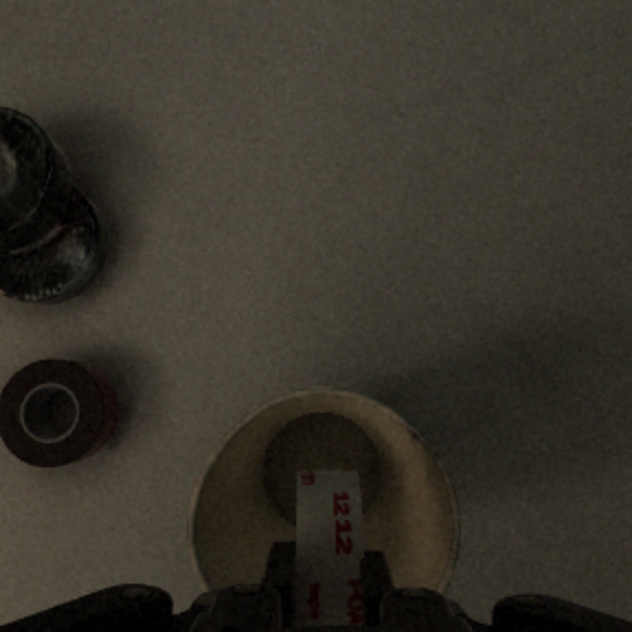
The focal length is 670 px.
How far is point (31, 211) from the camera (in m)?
0.31
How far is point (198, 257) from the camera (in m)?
0.36
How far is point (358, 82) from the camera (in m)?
0.37
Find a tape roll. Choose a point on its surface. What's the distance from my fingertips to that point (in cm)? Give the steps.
Where the fingertips would meet: pixel (327, 593), depth ≈ 16.0 cm
Tape roll: pixel (23, 420), depth ≈ 32.4 cm
Ahead = object depth - fingertip depth = 32.4 - 16.0 = 16.4 cm
Right of the fingertips ≈ -14.6 cm
Down from the fingertips ≈ -1.6 cm
Distance = √(ahead² + right² + down²) = √(16.4² + (-14.6)² + (-1.6)²) = 22.0 cm
